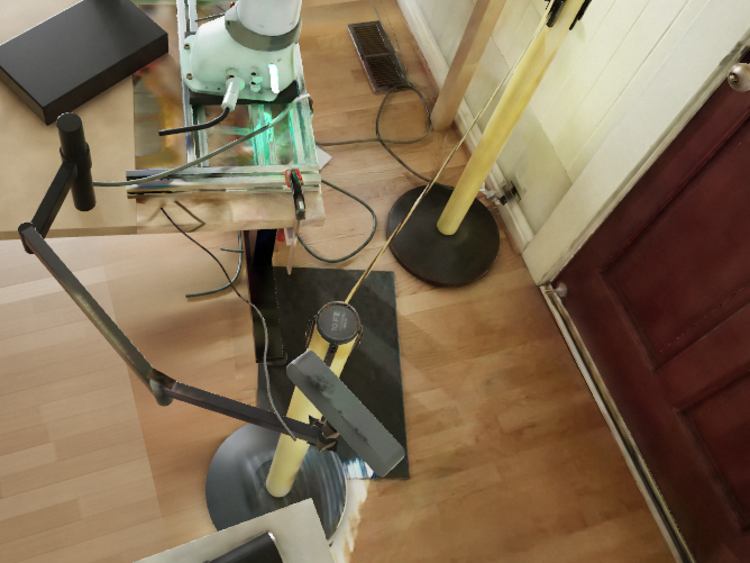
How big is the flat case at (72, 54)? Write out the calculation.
Physical size ≈ 29.7 cm
Opposite edges: (12, 92), (143, 11)
Size in pixels = √((143 - 12)² + (92 - 11)²) = 154 px
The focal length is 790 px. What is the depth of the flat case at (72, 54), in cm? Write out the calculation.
Distance = focal length · physical size / size in pixels = 790 · 29.7 / 154 = 152.4 cm
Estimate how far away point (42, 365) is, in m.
2.06
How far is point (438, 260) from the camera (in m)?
2.34
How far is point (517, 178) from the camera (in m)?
2.41
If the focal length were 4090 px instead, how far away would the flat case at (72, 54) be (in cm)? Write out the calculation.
Distance = focal length · physical size / size in pixels = 4090 · 29.7 / 154 = 788.8 cm
